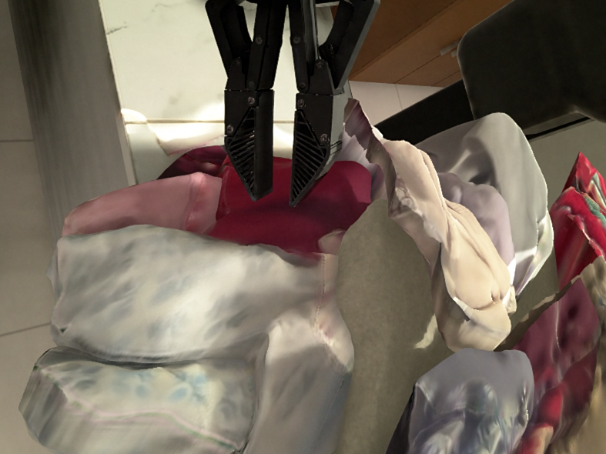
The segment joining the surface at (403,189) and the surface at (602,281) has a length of 190mm.
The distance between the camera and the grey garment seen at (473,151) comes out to 294mm.
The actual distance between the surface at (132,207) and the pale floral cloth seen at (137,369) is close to 134mm.
